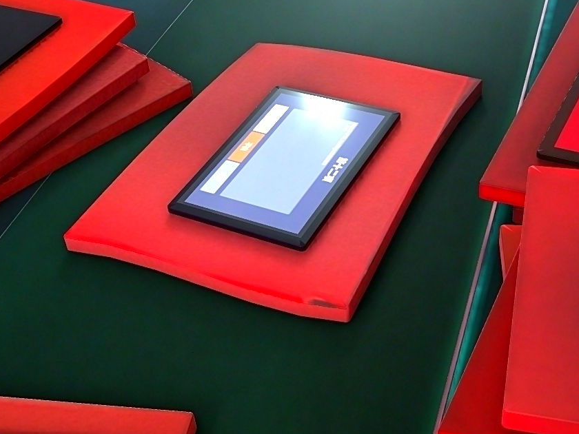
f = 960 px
Question: What is the depth value of the black tablet at [280, 238] (millimetres)? Digits only.
Answer: 961

Question: Which is at less depth: the surface at [174, 410] or the surface at [458, 27]?
Answer: surface at [174, 410]

Question: Tell me which of the tablet screen at [278, 187] and the surface at [146, 49] is more distant from the lens.
Answer: surface at [146, 49]

Question: Taking depth into account, what's the distance between the tablet screen at [278, 187] and the surface at [42, 196] (millimetres)? Digits only.
Answer: 281

Question: Depth of the red tray at [338, 275] from the viewer (millimetres)? Digits only.
Answer: 928

